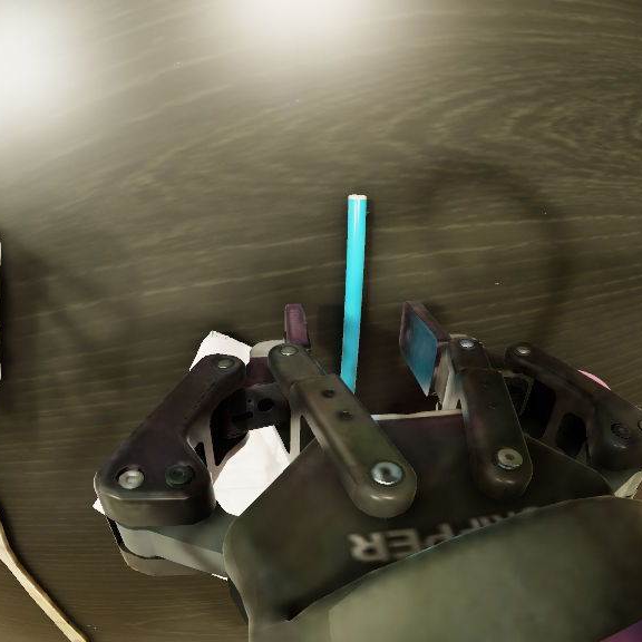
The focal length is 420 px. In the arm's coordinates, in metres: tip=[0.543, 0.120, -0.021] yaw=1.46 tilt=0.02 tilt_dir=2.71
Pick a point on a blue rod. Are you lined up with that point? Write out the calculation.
Blue rod: at (353, 279)
Going straight down, the gripper lands at: (346, 313)
Error right in the picture: about 0.002 m
Error up in the picture: about 0.015 m
Picture right, in the arm's axes = (cos(yaw), sin(yaw)) = (cos(1.46), sin(1.46)) = (0.111, 0.994)
Picture up, in the arm's axes = (-sin(yaw), cos(yaw)) = (-0.994, 0.111)
Move = error right * picture right + error up * picture up = 0.002 * (0.111, 0.994) + 0.015 * (-0.994, 0.111) = (-0.015, 0.004) m
Target = tip + move = (0.543, 0.120) + (-0.015, 0.004) = (0.528, 0.124) m
Distance to move = sqrt((-0.015)^2 + 0.004^2) = 0.016 m
Lined up (within 0.02 m)? 0.016 < 0.02, so yes
